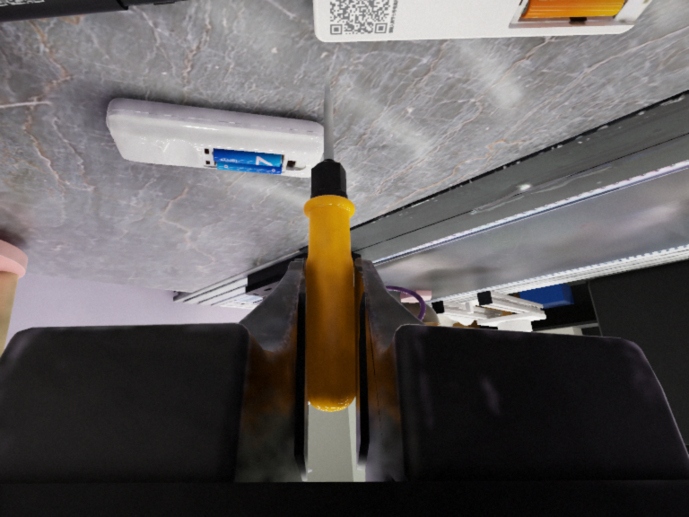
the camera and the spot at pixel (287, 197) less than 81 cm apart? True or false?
true
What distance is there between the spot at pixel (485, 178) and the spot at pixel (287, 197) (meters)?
0.184 m
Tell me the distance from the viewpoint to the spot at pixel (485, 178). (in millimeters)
354 mm
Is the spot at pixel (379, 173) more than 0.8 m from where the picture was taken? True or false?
false
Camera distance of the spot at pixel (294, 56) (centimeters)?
21.0 cm
